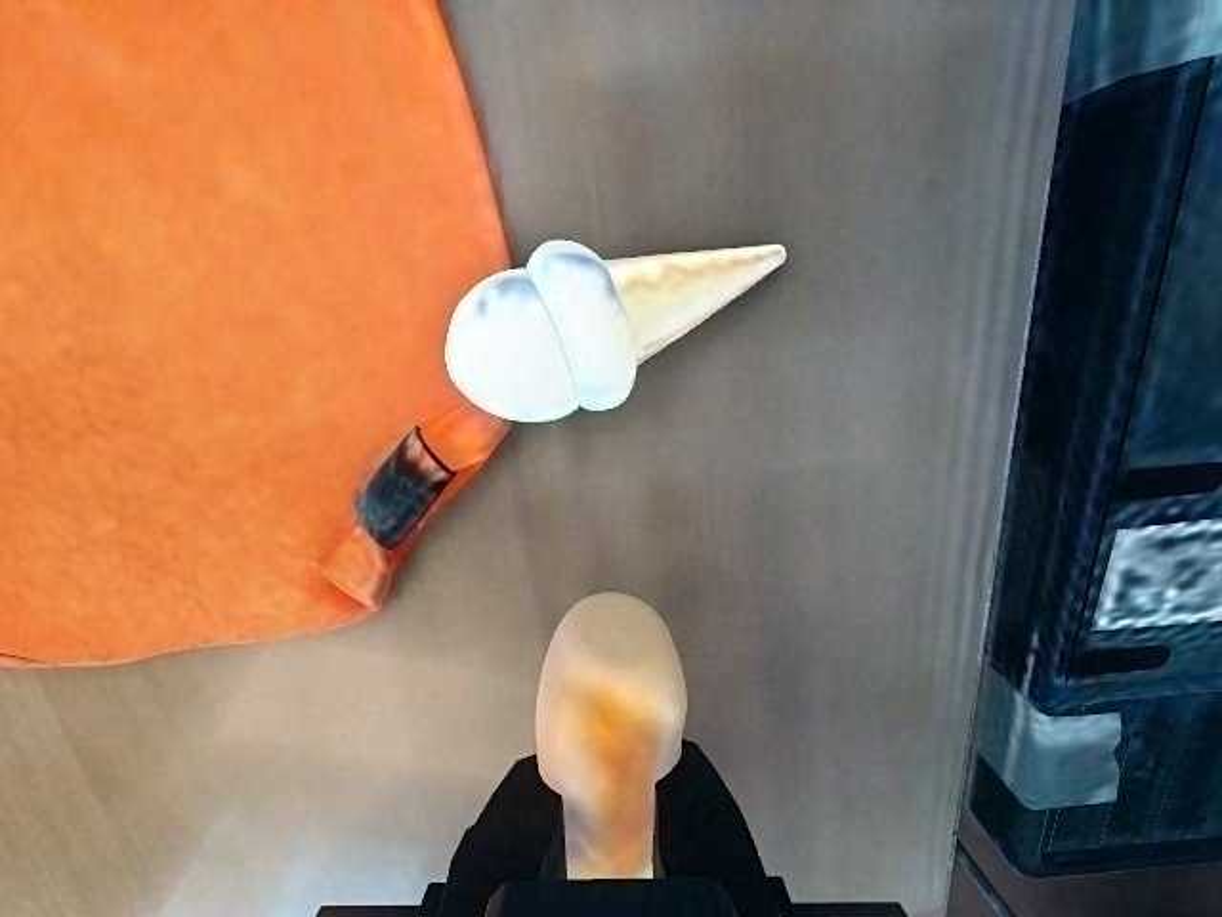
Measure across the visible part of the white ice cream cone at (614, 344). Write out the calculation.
Physical span ≈ 3.5 cm
Edge pixels: (613, 406), (616, 260)
Apparent span = √((616 - 613)² + (406 - 260)²) = 146 px
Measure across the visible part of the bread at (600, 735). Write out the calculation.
Physical span ≈ 3.1 cm
Edge pixels: (537, 735), (681, 735)
Apparent span = 681 - 537 = 144 px
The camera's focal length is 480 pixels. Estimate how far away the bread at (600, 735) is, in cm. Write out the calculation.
Distance = focal length × physical span / apparent span = 480 × 3.1 / 144 = 10.3 cm
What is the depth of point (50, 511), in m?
0.150
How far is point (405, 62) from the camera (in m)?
0.121
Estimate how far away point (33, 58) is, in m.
0.118
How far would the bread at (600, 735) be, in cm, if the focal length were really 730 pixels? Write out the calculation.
Distance = focal length × physical span / apparent span = 730 × 3.1 / 144 = 15.7 cm
